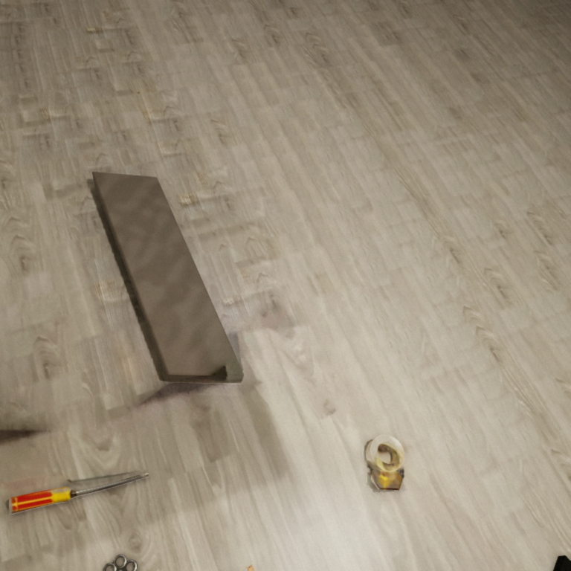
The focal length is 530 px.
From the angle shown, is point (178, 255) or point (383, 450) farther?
point (178, 255)

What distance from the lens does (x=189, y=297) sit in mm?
1159

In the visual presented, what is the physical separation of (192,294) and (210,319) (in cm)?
7.2

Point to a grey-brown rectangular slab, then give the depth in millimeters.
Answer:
[189, 342], 1106 millimeters

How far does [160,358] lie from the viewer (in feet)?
3.614

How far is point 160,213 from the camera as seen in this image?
1.259 metres

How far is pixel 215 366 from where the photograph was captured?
1.088 m

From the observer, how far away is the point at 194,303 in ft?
3.784

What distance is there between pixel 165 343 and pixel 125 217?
339 millimetres

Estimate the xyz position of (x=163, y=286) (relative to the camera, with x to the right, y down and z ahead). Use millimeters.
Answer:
(-268, 2, 1161)

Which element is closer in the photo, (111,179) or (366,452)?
(366,452)

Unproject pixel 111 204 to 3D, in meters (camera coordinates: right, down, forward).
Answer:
(-0.412, -0.193, 1.248)

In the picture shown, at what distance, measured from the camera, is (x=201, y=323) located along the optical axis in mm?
1132

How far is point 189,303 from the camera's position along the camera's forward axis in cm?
115.1

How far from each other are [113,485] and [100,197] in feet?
2.182

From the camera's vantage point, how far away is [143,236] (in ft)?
3.997

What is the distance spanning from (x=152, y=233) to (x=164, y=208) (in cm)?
7.8
